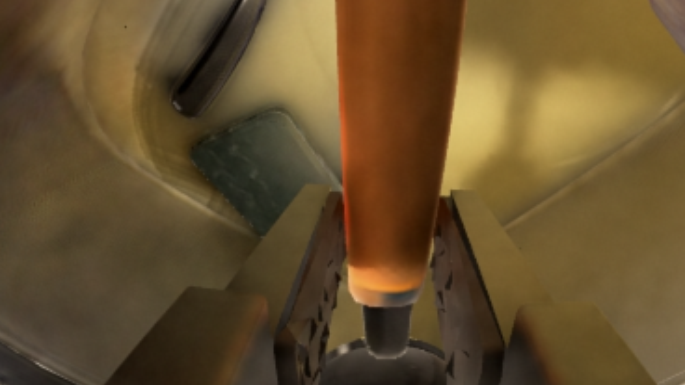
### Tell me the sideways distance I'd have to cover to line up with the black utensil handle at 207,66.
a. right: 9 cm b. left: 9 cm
b. left: 9 cm

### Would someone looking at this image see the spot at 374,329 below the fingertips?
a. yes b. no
a. yes

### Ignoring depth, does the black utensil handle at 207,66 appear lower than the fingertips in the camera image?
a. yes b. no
b. no

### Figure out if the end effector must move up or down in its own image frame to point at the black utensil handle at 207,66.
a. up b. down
a. up

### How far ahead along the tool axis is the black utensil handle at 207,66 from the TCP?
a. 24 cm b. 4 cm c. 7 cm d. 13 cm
d. 13 cm

